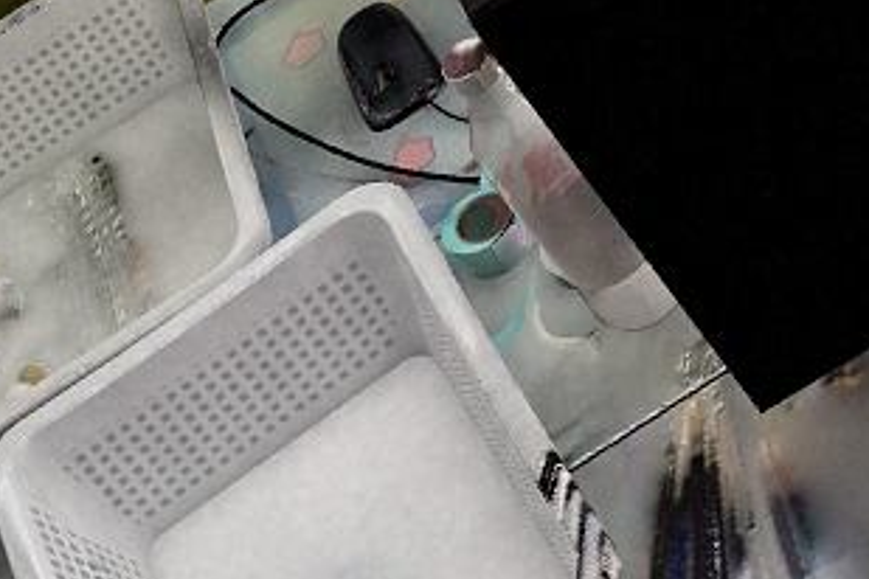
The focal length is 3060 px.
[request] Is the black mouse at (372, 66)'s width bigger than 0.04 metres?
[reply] yes
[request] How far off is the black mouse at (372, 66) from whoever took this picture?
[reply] 2.07 metres
